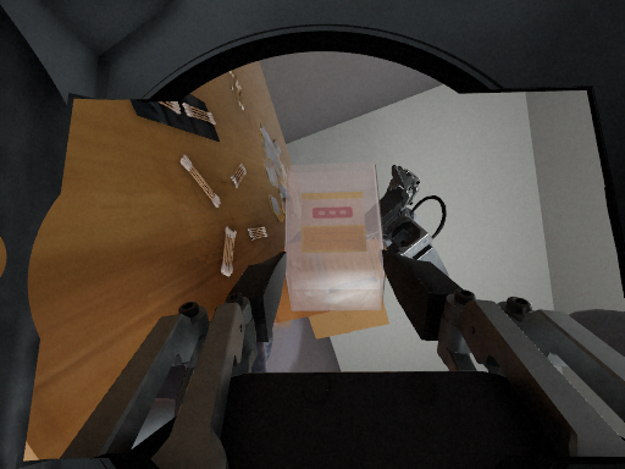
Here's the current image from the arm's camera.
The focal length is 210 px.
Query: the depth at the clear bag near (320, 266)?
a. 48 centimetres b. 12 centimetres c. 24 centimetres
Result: b.
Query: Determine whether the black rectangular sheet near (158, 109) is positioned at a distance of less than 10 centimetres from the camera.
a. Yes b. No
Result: b.
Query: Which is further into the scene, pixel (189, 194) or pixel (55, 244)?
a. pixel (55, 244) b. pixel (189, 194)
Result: b.
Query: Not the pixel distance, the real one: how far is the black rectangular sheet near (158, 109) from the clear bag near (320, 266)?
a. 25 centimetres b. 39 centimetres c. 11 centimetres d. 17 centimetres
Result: a.
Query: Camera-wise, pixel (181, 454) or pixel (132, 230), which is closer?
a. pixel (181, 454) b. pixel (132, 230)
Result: a.
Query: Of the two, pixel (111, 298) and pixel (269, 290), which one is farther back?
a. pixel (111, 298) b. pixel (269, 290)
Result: a.
